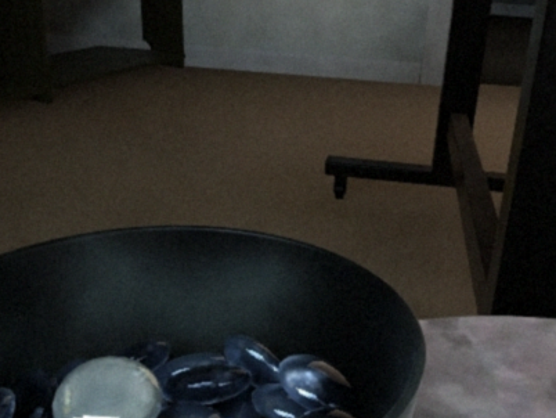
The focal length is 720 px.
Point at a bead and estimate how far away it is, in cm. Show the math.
Location: (327, 391)
Opposite edges: (279, 379), (355, 386)
Size in pixels = sqrt((355 - 279)^2 + (386 - 379)^2) = 76 px
Real size: about 1.6 cm
Distance = focal length * real size / size in pixels = 720 * 1.6 / 76 = 15.2 cm
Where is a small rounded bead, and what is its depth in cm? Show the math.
Location: (103, 415)
Opposite edges: (52, 402), (161, 402)
Size in pixels = 161 - 52 = 109 px
Real size: about 1.8 cm
Distance = focal length * real size / size in pixels = 720 * 1.8 / 109 = 11.9 cm
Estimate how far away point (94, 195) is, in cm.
172.5
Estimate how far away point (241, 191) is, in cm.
182.9
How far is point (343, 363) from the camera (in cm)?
15.4
